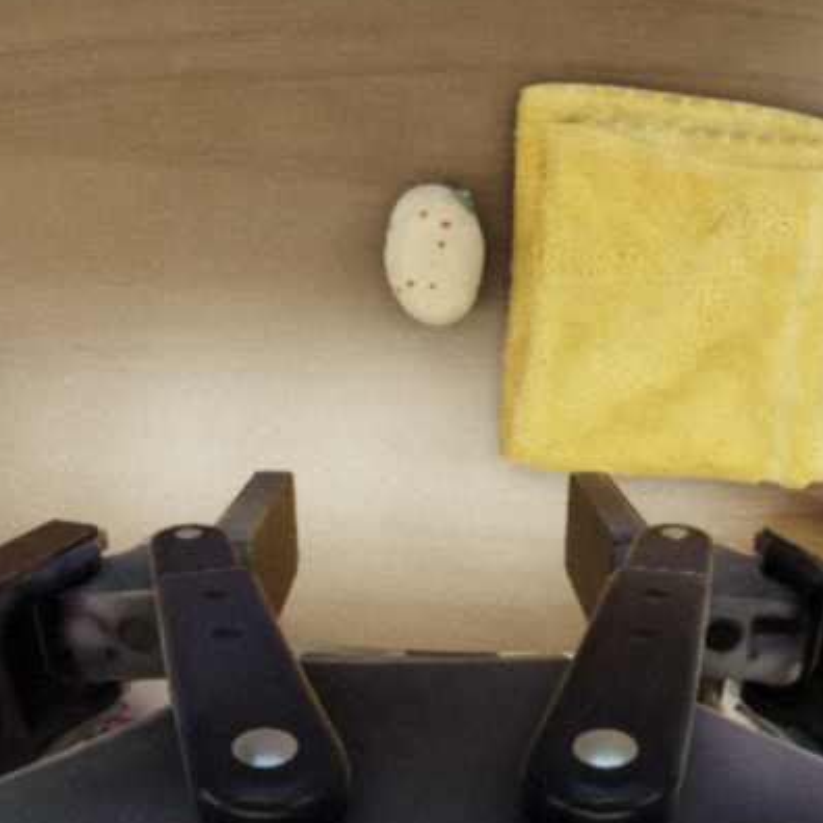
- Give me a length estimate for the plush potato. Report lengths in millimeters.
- roughly 59 mm
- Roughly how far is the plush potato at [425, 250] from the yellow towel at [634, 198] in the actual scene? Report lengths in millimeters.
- roughly 96 mm
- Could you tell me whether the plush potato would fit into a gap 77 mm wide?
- yes
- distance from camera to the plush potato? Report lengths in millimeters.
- roughly 298 mm
